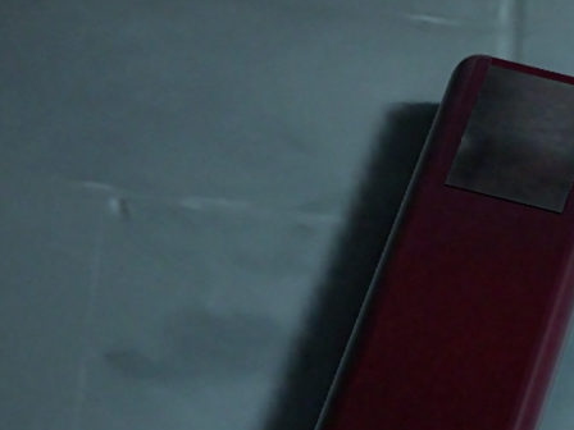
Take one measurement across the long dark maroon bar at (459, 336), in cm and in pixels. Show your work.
True span: about 4.7 cm
Opposite edges: (362, 305), (558, 368)
Span in the image = sqrt((558 - 362)^2 + (368 - 305)^2) = 206 px
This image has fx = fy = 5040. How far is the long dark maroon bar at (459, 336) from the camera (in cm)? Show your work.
Depth = focal length * true span / span in the image = 5040 * 4.7 / 206 = 115.0 cm
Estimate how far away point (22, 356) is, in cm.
114.4
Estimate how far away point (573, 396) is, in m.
1.169
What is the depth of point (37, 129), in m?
1.217
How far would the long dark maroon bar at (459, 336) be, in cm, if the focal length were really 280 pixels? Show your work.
Depth = focal length * true span / span in the image = 280 * 4.7 / 206 = 6.4 cm
